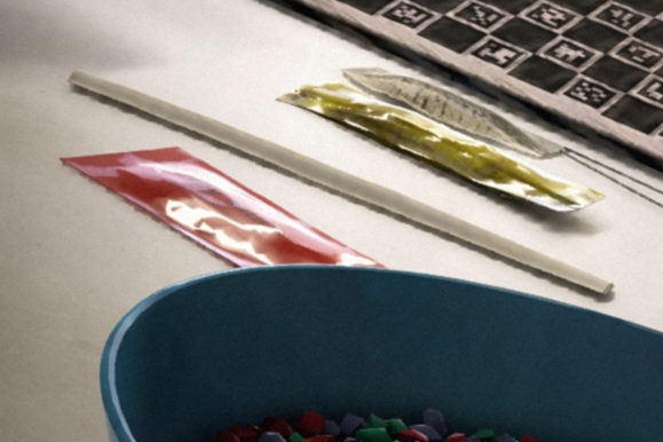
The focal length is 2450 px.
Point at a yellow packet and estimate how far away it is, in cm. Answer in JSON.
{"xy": [320, 96], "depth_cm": 81.0}
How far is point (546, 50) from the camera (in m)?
0.919
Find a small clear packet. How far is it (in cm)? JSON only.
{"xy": [381, 81], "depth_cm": 85.8}
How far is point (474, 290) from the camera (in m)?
0.453
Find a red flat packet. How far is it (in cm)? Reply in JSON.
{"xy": [239, 234], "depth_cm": 65.1}
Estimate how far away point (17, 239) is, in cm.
60.2
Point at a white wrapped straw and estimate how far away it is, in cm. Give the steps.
Pixel: (242, 141)
Opposite edges: (72, 73), (611, 288)
Size in the image = √((611 − 72)² + (288 − 73)²) = 580 px
Real size ≈ 17.6 cm
Depth = focal length × real size ÷ size in the image = 2450 × 17.6 ÷ 580 = 74.3 cm
